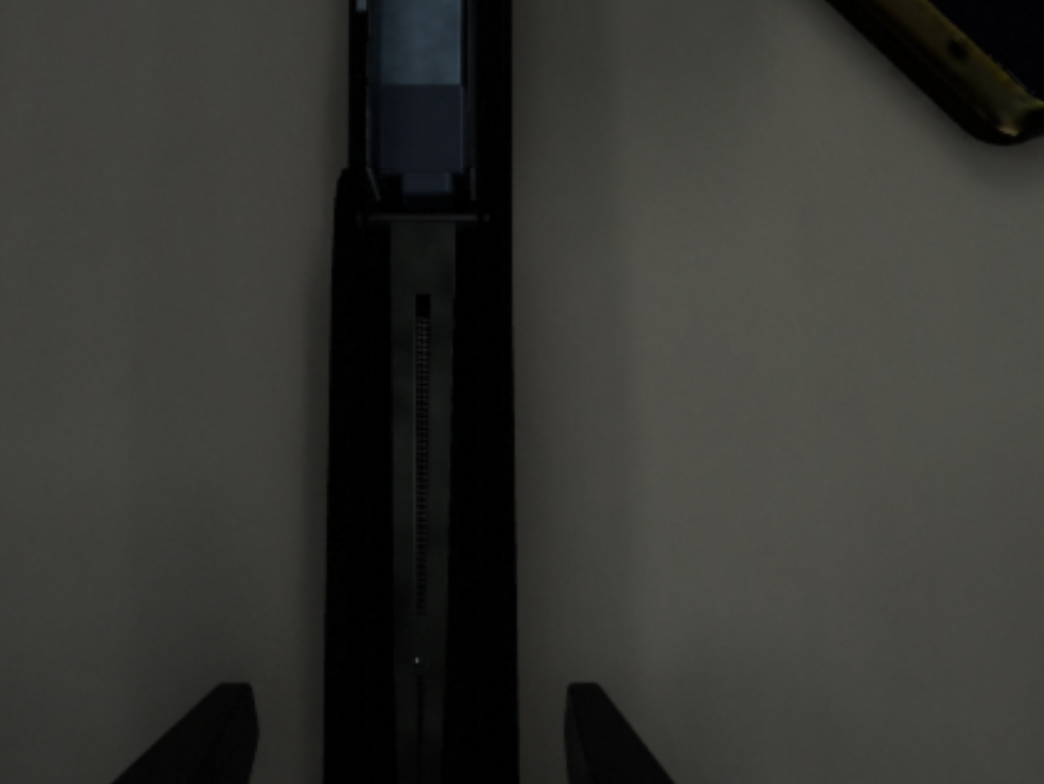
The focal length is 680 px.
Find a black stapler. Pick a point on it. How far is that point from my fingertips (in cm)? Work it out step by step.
Where the fingertips would meet: at (411, 710), depth: about 9.3 cm
Black stapler: at (416, 681), depth: about 9.3 cm
Forward = object depth - fingertip depth = 9.3 - 9.3 = 0.0 cm
Right of the fingertips: about 0.1 cm
Down from the fingertips: about -0.4 cm
Total distance = sqrt(forward^2 + right^2 + down^2) = sqrt(0.0^2 + 0.1^2 + (-0.4)^2) = 0.4 cm
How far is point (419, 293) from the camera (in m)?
0.101
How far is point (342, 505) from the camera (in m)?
0.100
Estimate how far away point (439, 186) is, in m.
0.100
